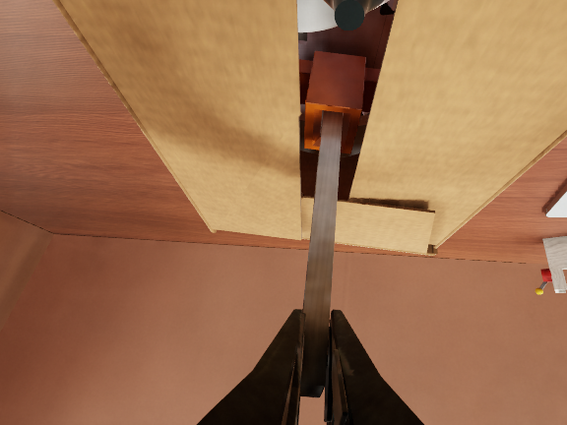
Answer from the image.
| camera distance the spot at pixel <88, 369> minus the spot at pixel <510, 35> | 23.3 inches. |
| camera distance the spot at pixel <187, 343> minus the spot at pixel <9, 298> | -5.5 inches. |
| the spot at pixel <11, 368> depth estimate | 27.5 inches. |
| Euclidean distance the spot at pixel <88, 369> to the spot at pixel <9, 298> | 11.2 inches. |
